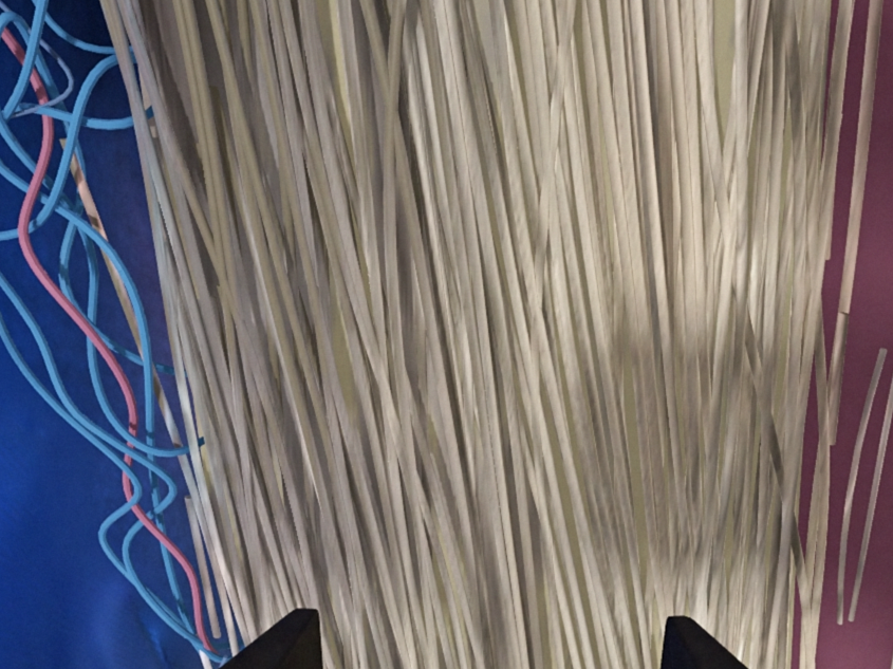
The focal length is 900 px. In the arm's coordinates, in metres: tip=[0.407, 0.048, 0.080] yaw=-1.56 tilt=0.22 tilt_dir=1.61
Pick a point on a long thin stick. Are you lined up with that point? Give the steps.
Long thin stick: pixel (721, 541)
Where the gripper would land: (607, 315)
Offset right in the picture ≈ 0.035 m
Offset up in the picture ≈ -0.063 m
Picture right, in the arm's axes = (cos(yaw), sin(yaw)) = (cos(-1.56), sin(-1.56)) = (0.011, -1.000)
Picture up, in the arm's axes = (-sin(yaw), cos(yaw)) = (1.000, 0.011)
Move = offset right · picture right + offset up · picture up = 0.035 · (0.011, -1.000) + (-0.063) · (1.000, 0.011) = (-0.063, -0.036) m
Goal = tip + move = (0.407, 0.048) + (-0.063, -0.036) = (0.344, 0.012) m
Distance to move = √((-0.063)² + (-0.036)²) = 0.073 m
Lined up (within 0.02 m)? 0.073 ≥ 0.02, so no
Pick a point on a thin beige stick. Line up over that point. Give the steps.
Thin beige stick: pixel (884, 443)
Where the gripper would land: (607, 315)
Offset right in the picture ≈ 0.073 m
Offset up in the picture ≈ -0.034 m
Picture right, in the arm's axes = (cos(yaw), sin(yaw)) = (cos(-1.56), sin(-1.56)) = (0.011, -1.000)
Picture up, in the arm's axes = (-sin(yaw), cos(yaw)) = (1.000, 0.011)
Move = offset right · picture right + offset up · picture up = 0.073 · (0.011, -1.000) + (-0.034) · (1.000, 0.011) = (-0.033, -0.073) m
Goal = tip + move = (0.407, 0.048) + (-0.033, -0.073) = (0.374, -0.025) m
Distance to move = √((-0.033)² + (-0.073)²) = 0.080 m
Lined up before moving (within 0.02 m)? 0.080 ≥ 0.02, so no
